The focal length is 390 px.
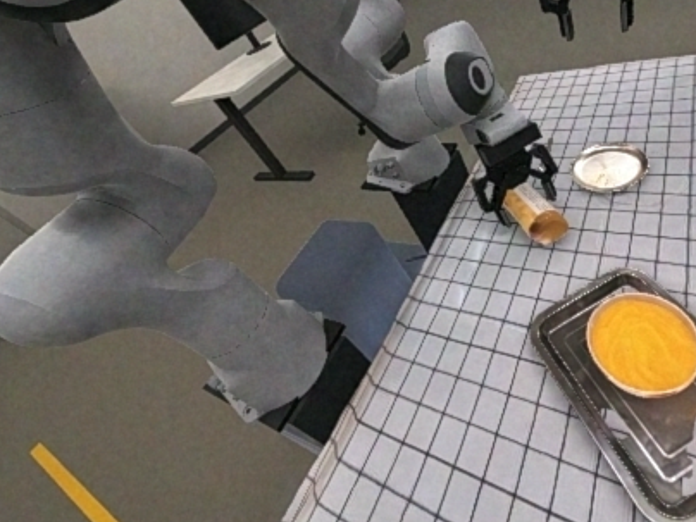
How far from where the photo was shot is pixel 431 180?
2.791 feet

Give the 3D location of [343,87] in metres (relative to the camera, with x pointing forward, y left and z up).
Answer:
(0.463, -0.003, 0.215)

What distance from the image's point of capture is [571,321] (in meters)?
0.50

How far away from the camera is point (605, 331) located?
42.4cm

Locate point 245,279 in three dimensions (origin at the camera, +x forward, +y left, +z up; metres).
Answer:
(0.616, 0.120, -0.014)

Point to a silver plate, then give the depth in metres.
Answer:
(603, 169), 0.609 metres

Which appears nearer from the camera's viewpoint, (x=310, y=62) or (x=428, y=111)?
(x=310, y=62)

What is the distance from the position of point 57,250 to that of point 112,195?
7.1 cm

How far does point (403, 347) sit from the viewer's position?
637 mm

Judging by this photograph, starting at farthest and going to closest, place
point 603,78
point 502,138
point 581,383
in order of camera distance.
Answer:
point 603,78
point 502,138
point 581,383

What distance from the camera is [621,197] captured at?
558mm

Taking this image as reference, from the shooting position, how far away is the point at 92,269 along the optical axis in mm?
469

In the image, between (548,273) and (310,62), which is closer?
(310,62)

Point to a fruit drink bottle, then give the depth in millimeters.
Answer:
(545,219), 553 millimeters

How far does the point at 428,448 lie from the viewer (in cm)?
52.9

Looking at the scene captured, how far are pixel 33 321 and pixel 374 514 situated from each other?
1.306ft

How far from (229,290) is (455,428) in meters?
0.34

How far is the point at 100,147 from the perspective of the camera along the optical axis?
0.41m

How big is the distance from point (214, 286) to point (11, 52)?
30.8 cm
